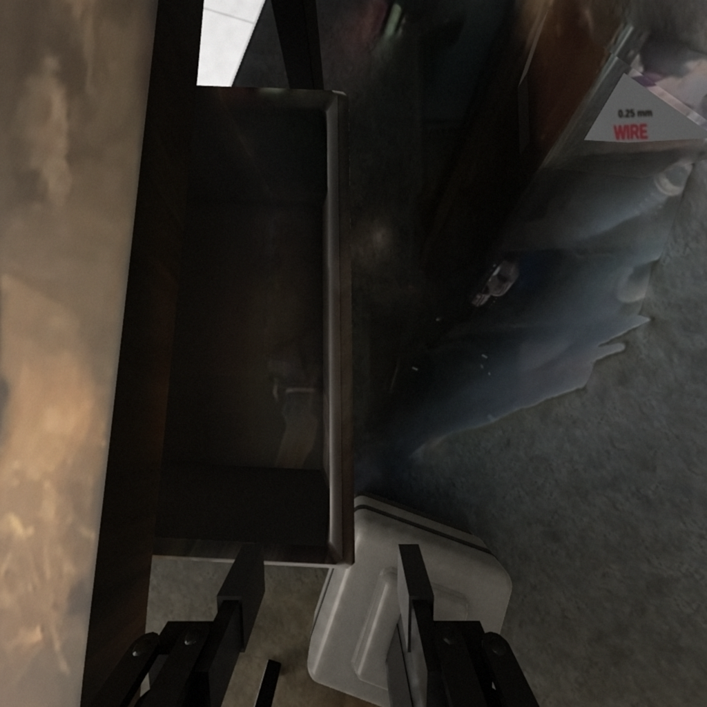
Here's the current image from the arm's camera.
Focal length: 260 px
### Advance the TCP 7 centimetres along its approach direction: would it remain short of the surface at <347, 109>?
yes

### I'm teleoperating. How do I nudge the gripper in its own frame to get to the surface at <312, 172>, in cm? Use signs: + is left and up and forward.
[3.1, 22.7, 18.0]

### Which way, and how far, should the hand shift sideways to be centered on the surface at <347, 109>, in cm? Count left as positive.
-0.3

### Across and up/down, how far is the surface at <304, 174> from where the TCP is pointing, in cm? Count left and up as positive.
[4.0, 22.7]

